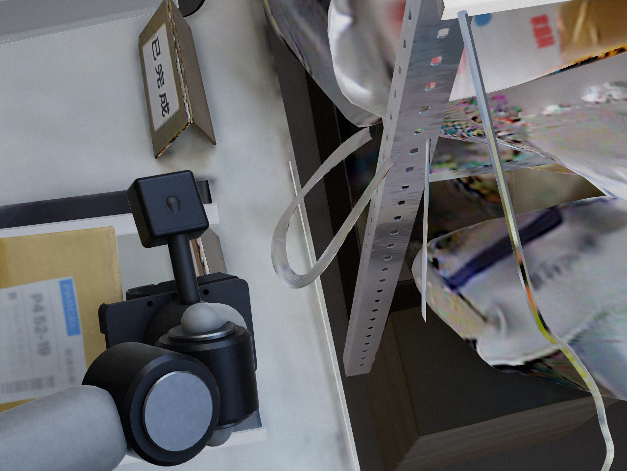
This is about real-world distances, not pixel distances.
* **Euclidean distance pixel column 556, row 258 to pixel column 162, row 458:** 2 feet
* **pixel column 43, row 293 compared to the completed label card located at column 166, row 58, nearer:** Pixel column 43, row 293
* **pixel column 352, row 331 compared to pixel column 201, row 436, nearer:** Pixel column 201, row 436
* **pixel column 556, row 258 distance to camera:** 6 feet
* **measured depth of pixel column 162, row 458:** 4 feet
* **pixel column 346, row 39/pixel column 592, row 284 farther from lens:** Pixel column 592, row 284
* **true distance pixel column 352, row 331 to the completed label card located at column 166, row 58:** 2 feet
